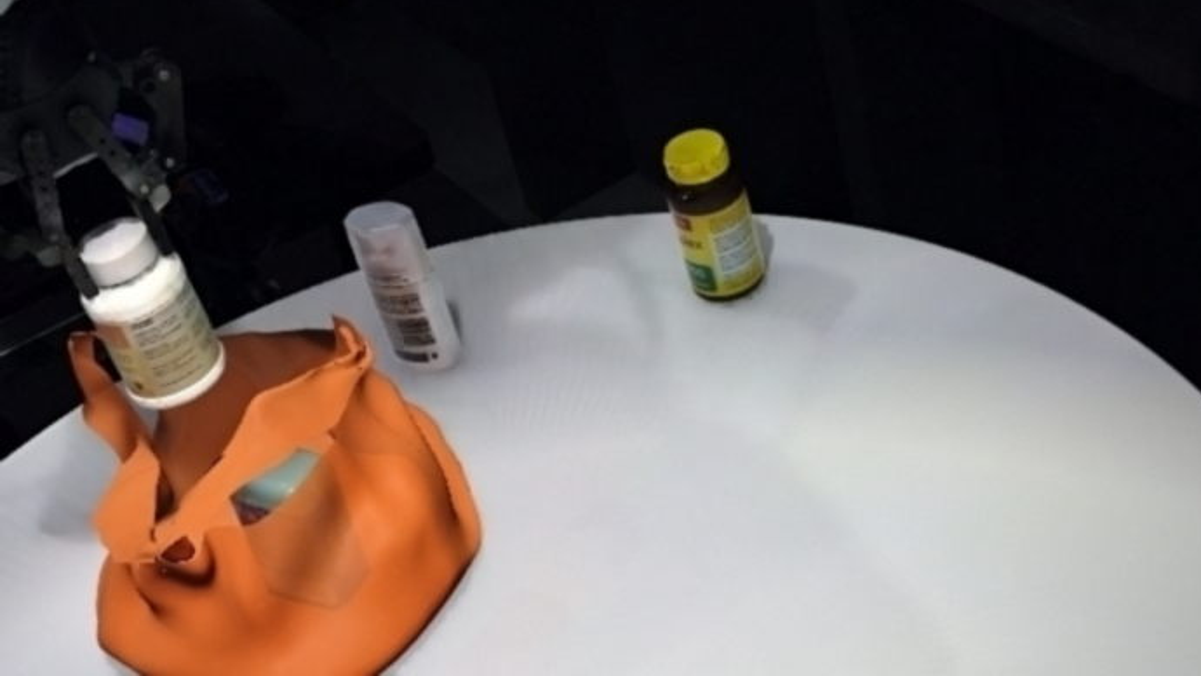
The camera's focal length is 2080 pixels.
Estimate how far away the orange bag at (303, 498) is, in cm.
119.8
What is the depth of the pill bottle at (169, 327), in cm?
108.0
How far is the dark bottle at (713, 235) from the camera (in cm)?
132.4
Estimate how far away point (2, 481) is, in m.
1.360
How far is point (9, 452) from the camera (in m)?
1.492
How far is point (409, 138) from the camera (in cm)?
163.9
